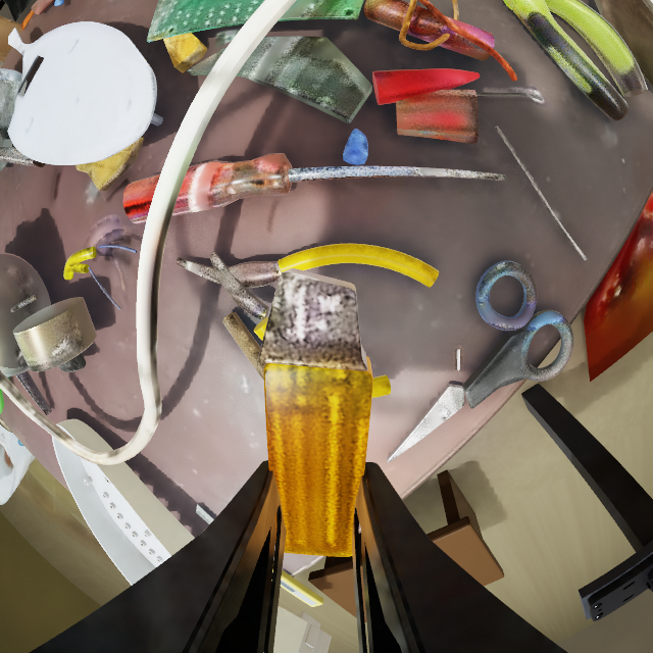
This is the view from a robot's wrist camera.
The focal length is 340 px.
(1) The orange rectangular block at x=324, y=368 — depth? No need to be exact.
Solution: Estimated at 0.07 meters.
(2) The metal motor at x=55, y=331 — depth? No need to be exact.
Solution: Estimated at 0.13 meters.
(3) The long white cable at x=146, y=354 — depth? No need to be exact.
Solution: Estimated at 0.11 meters.
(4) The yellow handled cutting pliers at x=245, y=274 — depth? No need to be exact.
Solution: Estimated at 0.15 meters.
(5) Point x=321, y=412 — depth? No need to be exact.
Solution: Estimated at 0.07 meters.
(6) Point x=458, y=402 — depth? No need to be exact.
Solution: Estimated at 0.15 meters.
